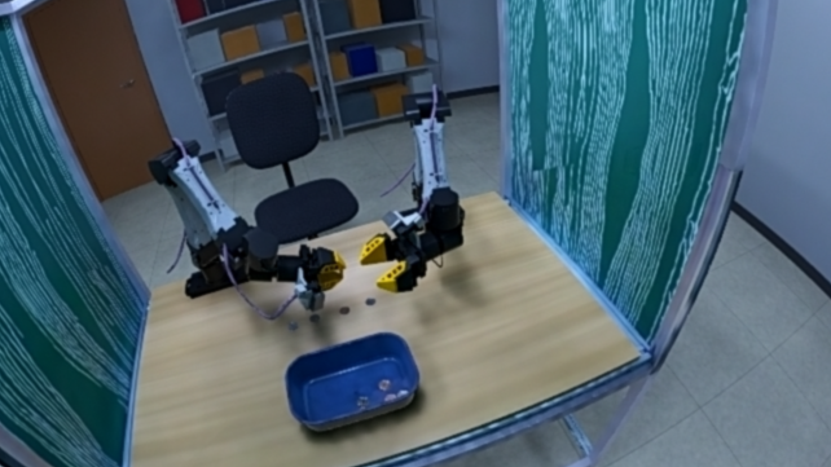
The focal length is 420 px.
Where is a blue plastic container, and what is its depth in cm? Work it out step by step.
Position in the image: (344, 378)
Opposite edges: (288, 400), (415, 362)
Size in the image = √((415 − 288)² + (400 − 362)²) = 133 px
Physical size ≈ 24.6 cm
Depth = focal length × physical size / size in the image = 420 × 24.6 / 133 = 77.7 cm
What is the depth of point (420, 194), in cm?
107.6
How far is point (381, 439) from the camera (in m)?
0.732
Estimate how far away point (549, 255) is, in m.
1.027
